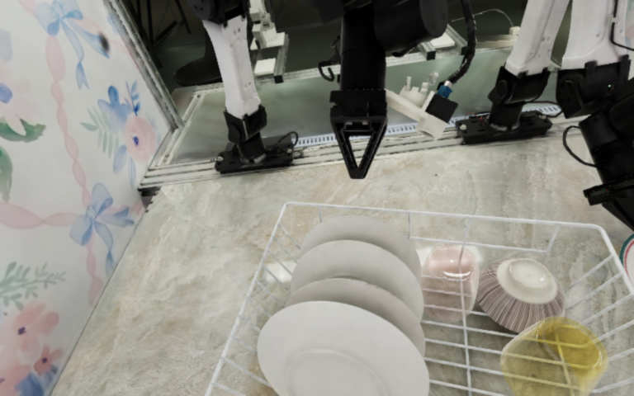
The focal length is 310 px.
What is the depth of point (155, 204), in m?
0.759
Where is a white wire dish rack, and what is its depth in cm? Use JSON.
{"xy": [228, 344], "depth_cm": 36.9}
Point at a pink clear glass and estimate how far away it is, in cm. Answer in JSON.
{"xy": [447, 279], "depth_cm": 38.6}
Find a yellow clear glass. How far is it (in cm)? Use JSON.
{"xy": [576, 360], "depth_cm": 30.9}
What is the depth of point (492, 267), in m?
0.450
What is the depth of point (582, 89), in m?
0.484
